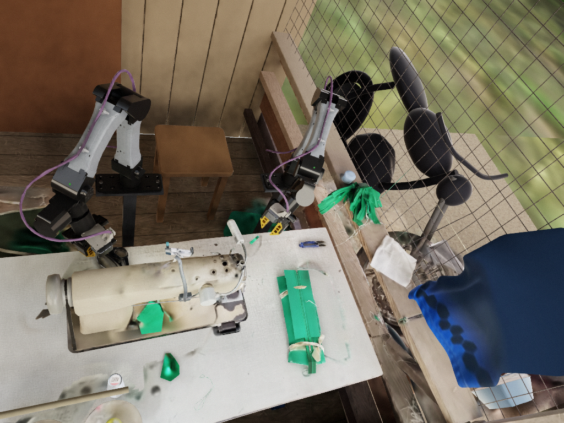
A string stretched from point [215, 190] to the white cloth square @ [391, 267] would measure 1.01 meters.
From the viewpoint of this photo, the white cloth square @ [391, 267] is 1.42 meters away.
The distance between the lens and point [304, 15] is 2.02 meters.
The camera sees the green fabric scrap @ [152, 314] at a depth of 1.12 meters.
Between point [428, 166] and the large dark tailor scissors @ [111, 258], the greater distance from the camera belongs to point [428, 166].
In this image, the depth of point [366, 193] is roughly 1.56 meters.
